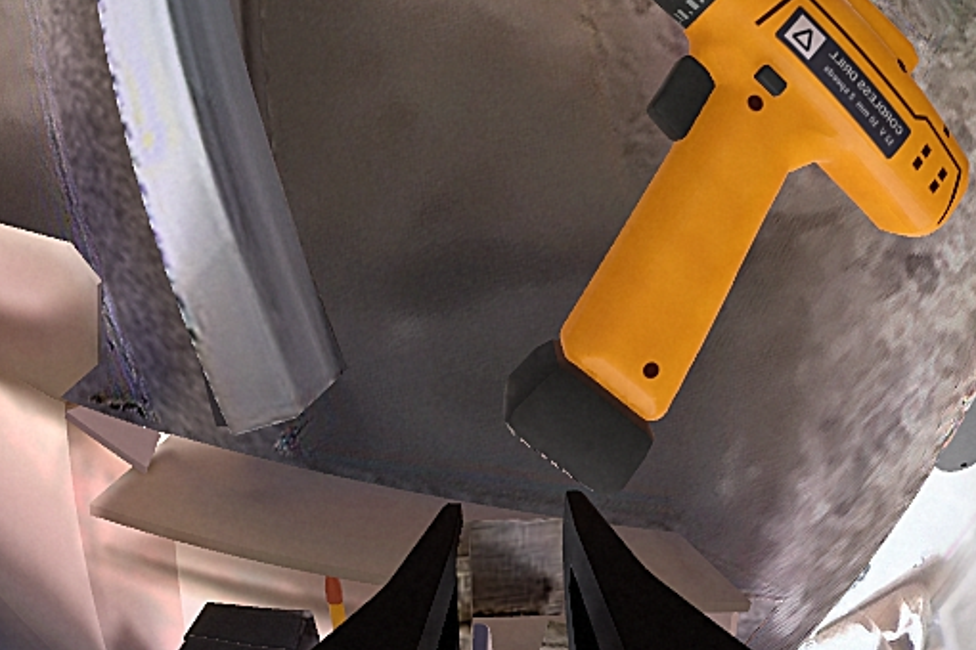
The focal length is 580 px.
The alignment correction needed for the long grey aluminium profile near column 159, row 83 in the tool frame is 8.8cm to the left and 8.6cm up.
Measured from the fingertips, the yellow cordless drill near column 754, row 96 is 14.2cm away.
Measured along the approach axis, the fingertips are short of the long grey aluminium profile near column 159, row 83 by 5.2cm.
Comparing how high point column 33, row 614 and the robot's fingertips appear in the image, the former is lower.
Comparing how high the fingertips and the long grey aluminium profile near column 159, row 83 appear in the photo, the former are lower.
